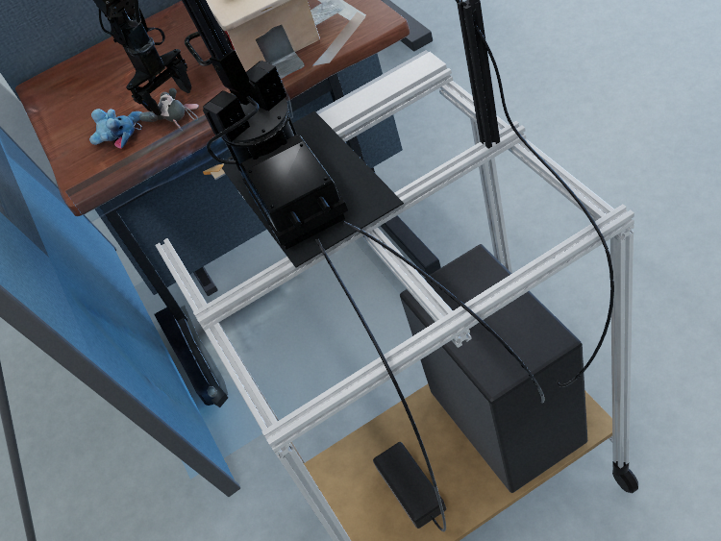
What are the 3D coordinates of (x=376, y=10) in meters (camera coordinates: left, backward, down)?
(-0.026, -1.389, -0.431)

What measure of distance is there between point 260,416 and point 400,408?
0.616 m

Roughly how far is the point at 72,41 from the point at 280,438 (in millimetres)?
950

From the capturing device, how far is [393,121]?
2013 mm

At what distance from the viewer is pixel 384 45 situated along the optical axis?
1.346m

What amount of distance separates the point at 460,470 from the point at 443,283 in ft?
1.133

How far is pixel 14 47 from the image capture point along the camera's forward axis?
1.466m

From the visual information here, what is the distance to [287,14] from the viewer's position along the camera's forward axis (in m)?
1.319

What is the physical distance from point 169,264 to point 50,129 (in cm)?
41.9

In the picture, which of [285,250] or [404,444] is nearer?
[285,250]

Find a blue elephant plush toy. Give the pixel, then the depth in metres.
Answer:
(114,127), 1.279 metres

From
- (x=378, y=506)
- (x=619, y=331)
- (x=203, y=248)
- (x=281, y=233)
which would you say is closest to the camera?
(x=281, y=233)

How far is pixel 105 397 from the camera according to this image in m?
1.351

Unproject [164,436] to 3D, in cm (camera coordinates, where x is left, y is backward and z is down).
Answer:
(34.6, -148.3, 29.4)

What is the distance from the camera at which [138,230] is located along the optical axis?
183.3 centimetres

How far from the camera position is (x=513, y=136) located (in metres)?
1.125

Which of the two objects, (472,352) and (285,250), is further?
(472,352)

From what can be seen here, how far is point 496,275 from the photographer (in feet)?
4.251
